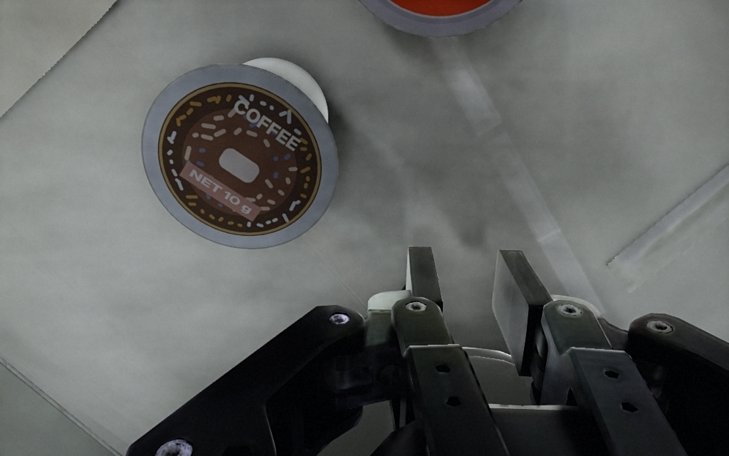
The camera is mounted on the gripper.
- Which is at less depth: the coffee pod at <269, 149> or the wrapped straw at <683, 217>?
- Pretty sure it's the coffee pod.
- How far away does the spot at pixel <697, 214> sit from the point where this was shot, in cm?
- Close to 19.0 cm.
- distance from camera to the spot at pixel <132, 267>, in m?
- Maybe 0.209 m.
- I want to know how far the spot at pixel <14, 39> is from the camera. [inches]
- Around 6.6 in.
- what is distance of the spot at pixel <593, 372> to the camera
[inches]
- Approximately 3.8 in.
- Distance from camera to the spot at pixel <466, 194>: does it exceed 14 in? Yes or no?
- no
